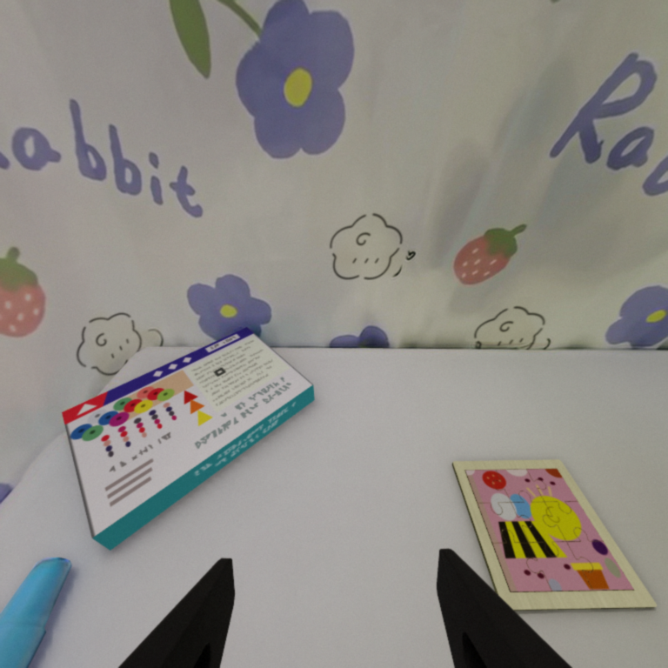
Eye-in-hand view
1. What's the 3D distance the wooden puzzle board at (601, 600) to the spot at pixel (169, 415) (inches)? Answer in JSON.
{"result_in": 15.4}
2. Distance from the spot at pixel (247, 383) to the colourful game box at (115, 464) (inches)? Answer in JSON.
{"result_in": 5.4}
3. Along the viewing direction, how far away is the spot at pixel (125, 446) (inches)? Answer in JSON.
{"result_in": 10.6}
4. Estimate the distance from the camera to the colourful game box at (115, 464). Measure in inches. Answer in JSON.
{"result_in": 10.1}
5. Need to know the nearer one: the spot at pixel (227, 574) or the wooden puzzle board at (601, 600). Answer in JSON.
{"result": "spot at pixel (227, 574)"}
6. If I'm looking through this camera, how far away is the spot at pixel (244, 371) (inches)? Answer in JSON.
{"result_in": 13.7}
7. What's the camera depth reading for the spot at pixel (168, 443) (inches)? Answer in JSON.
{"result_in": 10.7}
